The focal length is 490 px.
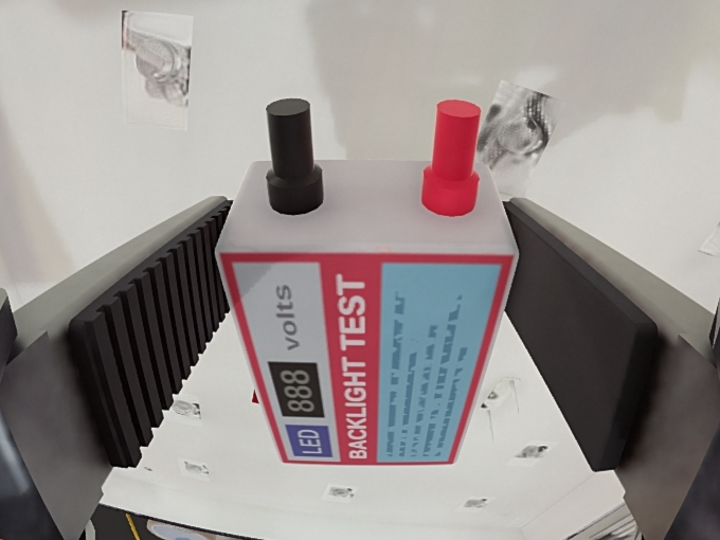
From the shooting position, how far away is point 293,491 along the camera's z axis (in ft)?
1.310

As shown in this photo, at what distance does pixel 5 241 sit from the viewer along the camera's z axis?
0.205 metres

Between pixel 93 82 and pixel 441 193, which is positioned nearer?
pixel 441 193

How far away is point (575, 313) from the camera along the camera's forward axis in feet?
0.196

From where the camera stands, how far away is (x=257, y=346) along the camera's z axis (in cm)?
10.5

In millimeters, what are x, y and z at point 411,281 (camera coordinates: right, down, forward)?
(10, 2, 90)

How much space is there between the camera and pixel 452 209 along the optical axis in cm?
9.0

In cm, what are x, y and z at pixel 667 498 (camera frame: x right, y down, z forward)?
(3.1, 2.3, 3.8)

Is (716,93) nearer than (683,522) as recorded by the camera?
No

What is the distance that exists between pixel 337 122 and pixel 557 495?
0.403m

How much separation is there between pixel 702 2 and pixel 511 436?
0.288 metres

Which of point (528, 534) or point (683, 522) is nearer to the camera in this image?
point (683, 522)

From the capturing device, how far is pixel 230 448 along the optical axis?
344 millimetres

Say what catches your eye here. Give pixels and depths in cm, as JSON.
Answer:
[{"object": "white led tester box", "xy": [375, 355], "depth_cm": 10.5}]

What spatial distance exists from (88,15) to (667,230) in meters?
0.247

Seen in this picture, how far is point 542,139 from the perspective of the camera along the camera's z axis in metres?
0.164

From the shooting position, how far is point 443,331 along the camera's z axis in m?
0.100

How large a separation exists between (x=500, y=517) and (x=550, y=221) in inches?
17.87
